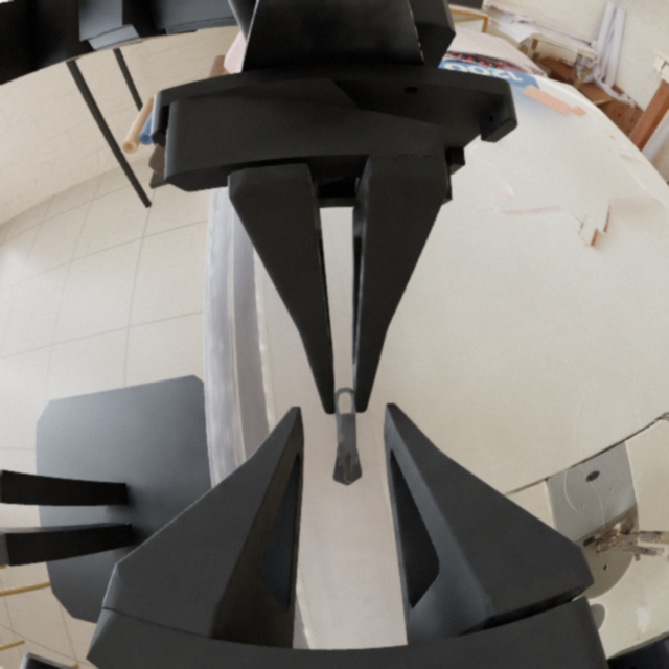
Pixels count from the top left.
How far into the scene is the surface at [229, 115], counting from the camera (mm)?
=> 67
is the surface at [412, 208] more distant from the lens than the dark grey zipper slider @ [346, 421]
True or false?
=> false
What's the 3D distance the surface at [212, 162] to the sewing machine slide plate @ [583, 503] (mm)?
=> 217
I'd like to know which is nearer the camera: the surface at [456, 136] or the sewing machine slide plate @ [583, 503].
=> surface at [456, 136]
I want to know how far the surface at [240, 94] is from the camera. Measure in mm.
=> 65
